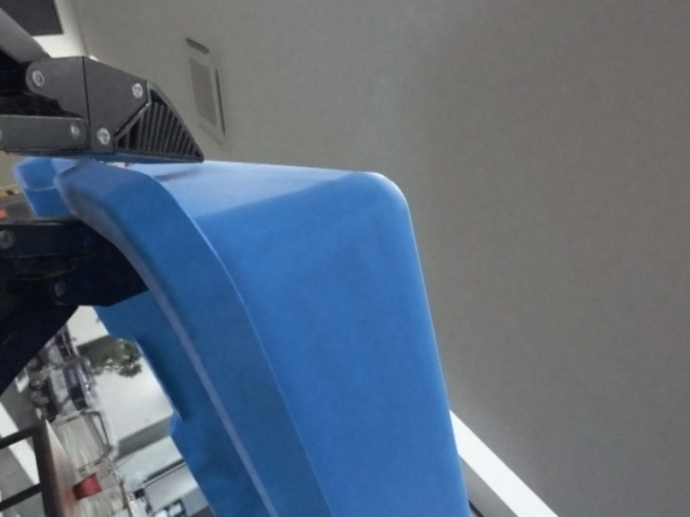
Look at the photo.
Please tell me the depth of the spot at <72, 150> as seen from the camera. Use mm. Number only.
120

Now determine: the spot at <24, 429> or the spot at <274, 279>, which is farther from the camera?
spot at <24, 429>

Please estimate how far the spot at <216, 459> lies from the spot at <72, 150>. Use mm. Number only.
292

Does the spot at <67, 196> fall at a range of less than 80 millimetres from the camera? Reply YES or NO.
NO

